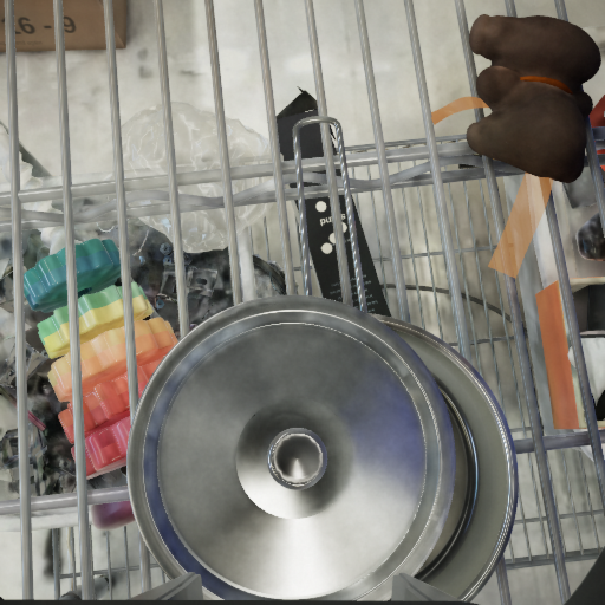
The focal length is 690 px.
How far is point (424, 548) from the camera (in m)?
0.205
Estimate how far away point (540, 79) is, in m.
0.246
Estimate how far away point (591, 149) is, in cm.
26.1
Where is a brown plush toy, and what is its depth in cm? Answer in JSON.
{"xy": [531, 106], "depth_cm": 24.3}
